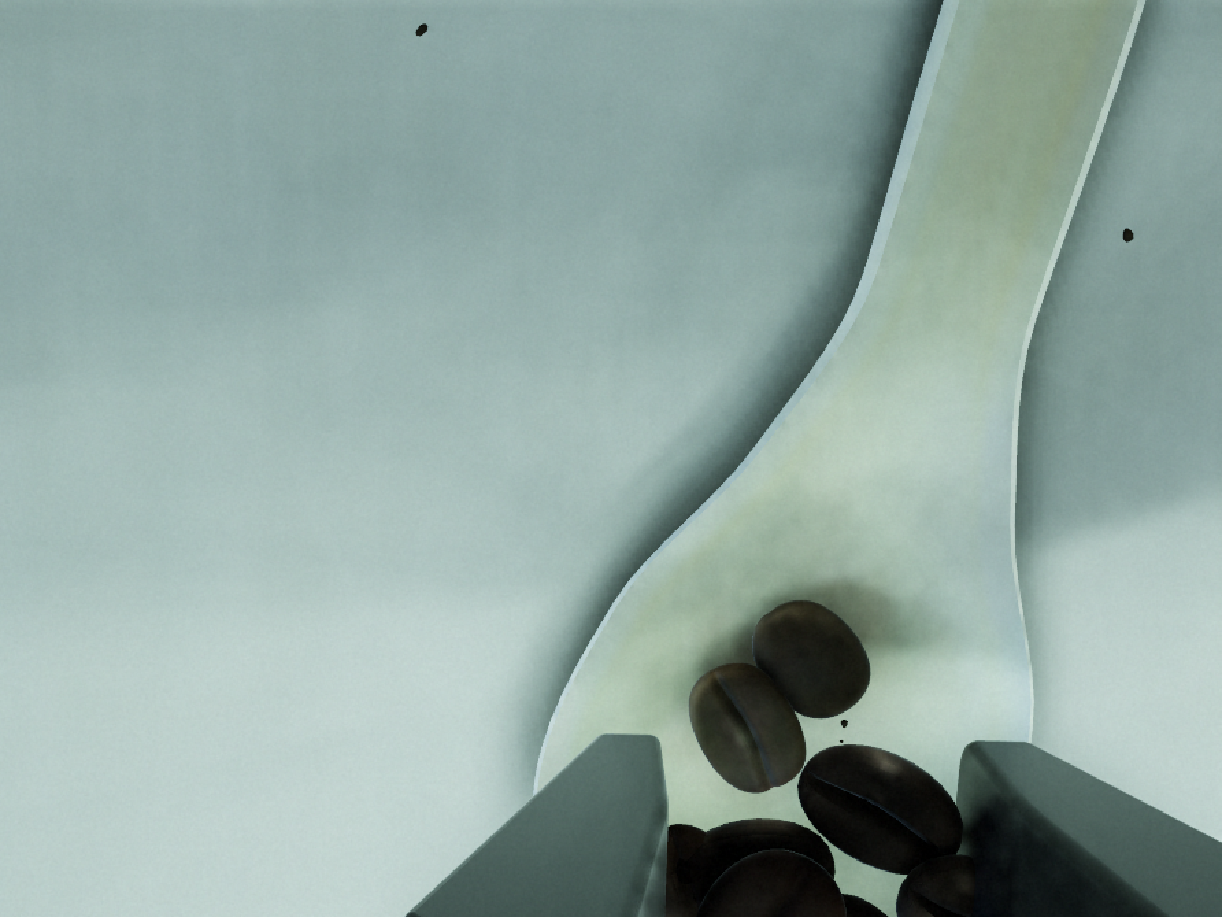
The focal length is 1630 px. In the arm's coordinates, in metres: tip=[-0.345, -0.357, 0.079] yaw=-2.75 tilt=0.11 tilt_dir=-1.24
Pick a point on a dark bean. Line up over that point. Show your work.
Dark bean: pixel (806, 633)
Going straight down, the gripper lands at: (772, 735)
Error right in the image ≈ 0.001 m
Error up in the image ≈ 0.008 m
Image right, in the arm's axes = (cos(yaw), sin(yaw)) = (cos(-2.75), sin(-2.75)) = (-0.924, -0.382)
Image up, in the arm's axes = (-sin(yaw), cos(yaw)) = (0.382, -0.924)
Move = error right × image right + error up × image up = 0.001 × (-0.924, -0.382) + 0.008 × (0.382, -0.924) = (0.002, -0.008) m
Goal = tip + move = (-0.345, -0.357) + (0.002, -0.008) = (-0.343, -0.365) m
Length of the move = √(0.002² + (-0.008)²) = 0.008 m
Lined up before the move (within 0.02 m)? 0.008 < 0.02, so yes
